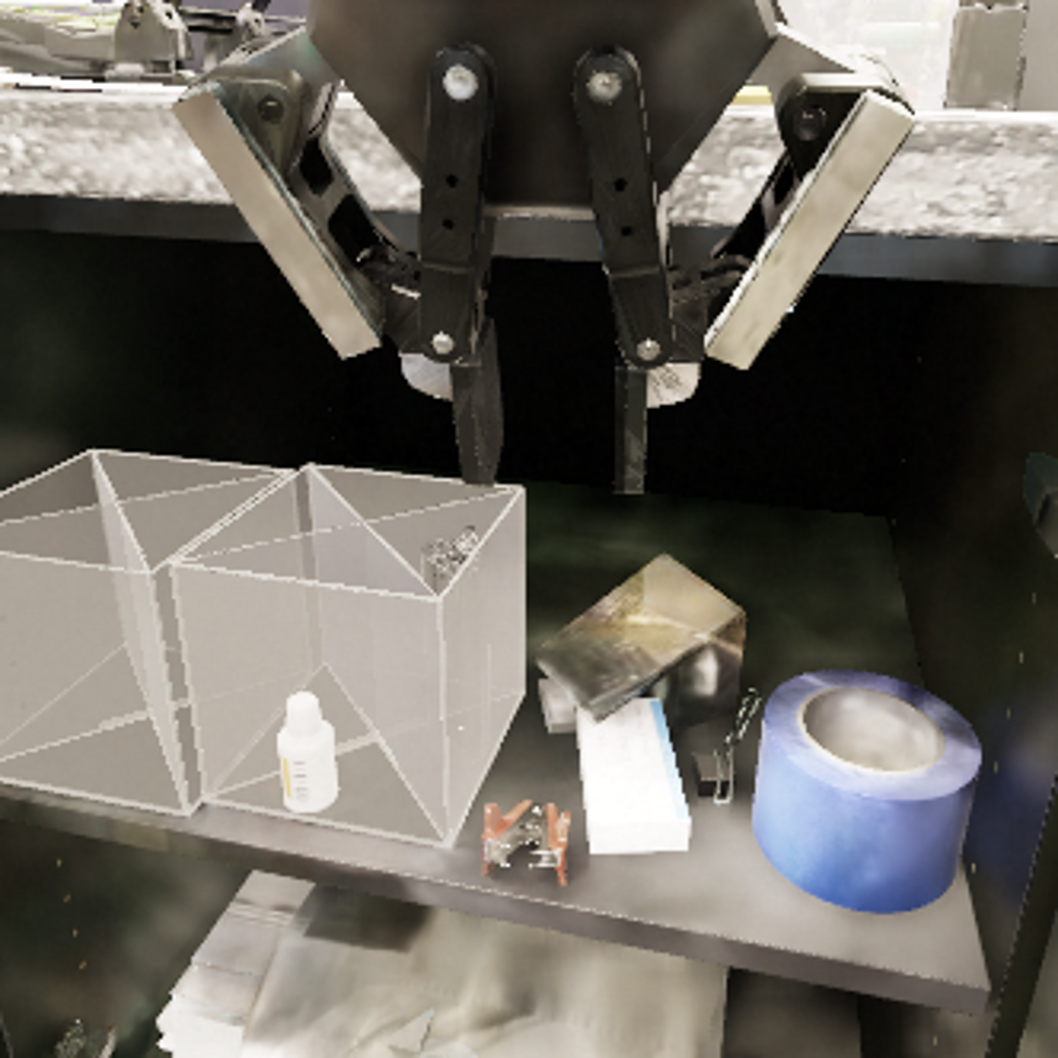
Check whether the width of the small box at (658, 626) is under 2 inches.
no
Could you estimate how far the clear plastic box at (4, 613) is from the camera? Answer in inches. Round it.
20 inches
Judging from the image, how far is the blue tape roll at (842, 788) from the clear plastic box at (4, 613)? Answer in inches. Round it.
18 inches
